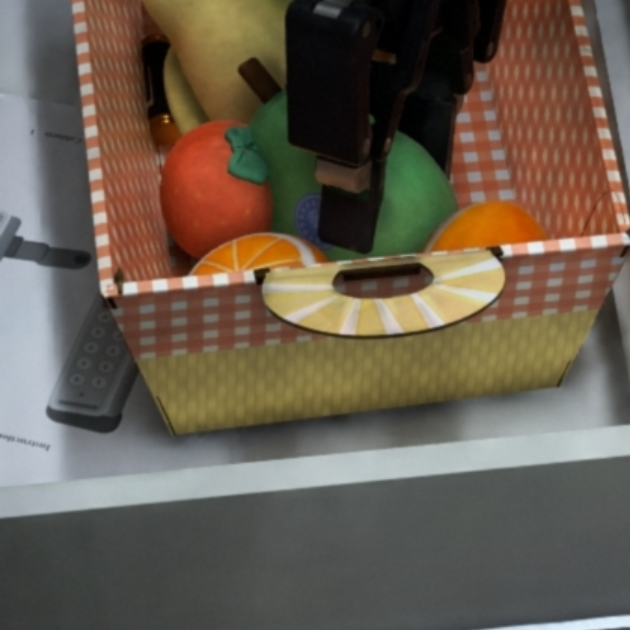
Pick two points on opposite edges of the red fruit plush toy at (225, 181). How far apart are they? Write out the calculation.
Actual size ~ 4.2 cm
Endpoints: (161, 207), (265, 165)
Size in the image = sqrt((265 - 161)**2 + (207 - 165)**2) = 112 px
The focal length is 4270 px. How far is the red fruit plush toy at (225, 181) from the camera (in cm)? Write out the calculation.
Distance from the camera = focal length * actual size / size in the image = 4270 * 4.2 / 112 = 160.1 cm
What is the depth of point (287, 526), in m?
1.376
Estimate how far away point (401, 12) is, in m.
1.460
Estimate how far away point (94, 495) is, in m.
1.362
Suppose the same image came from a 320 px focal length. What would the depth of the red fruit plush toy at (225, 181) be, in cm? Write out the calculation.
Distance from the camera = focal length * actual size / size in the image = 320 * 4.2 / 112 = 12.0 cm
